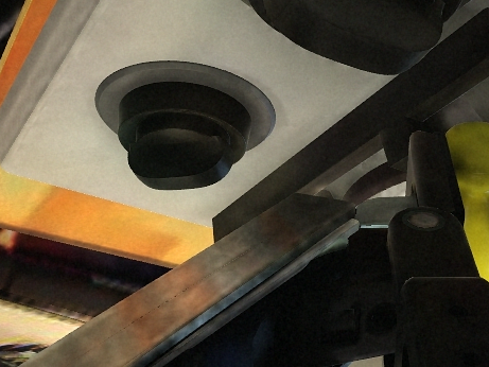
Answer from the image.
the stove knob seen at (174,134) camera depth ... 21 centimetres
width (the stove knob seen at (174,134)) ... 3 centimetres
